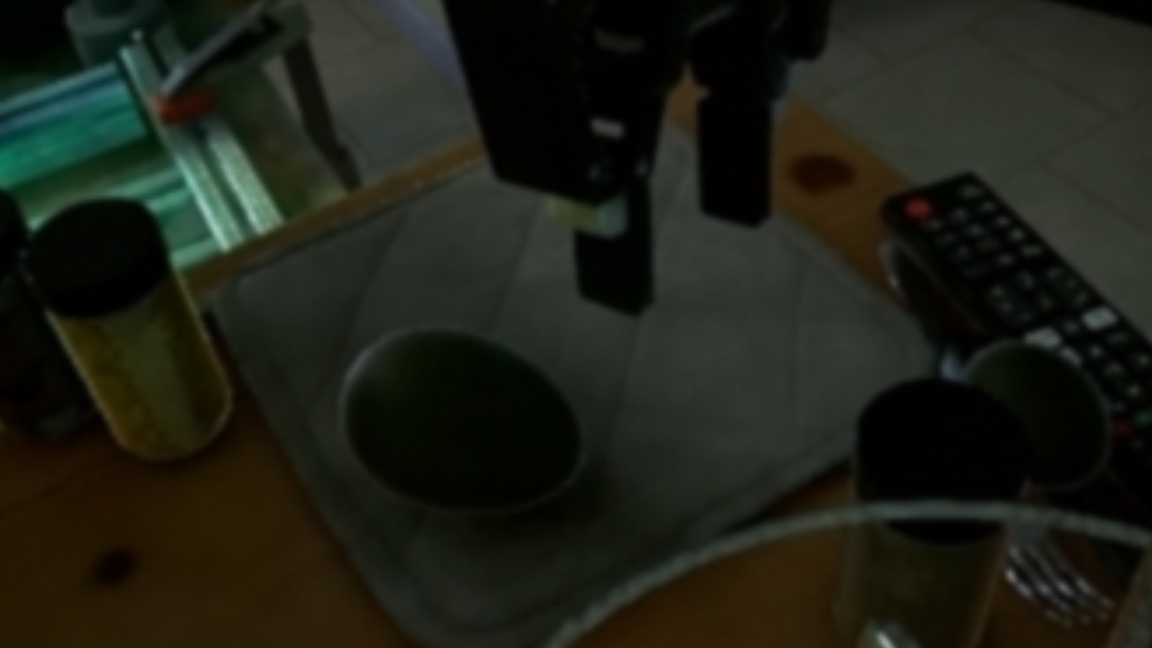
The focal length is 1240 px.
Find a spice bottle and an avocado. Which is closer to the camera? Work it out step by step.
Spice bottle: pixel (169, 362), depth ≈ 41.8 cm
Avocado: pixel (432, 415), depth ≈ 37.5 cm
Depths: 37.5 < 41.8
Closer: avocado
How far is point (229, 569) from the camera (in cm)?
41.5
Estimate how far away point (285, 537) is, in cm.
42.2
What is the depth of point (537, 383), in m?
0.39
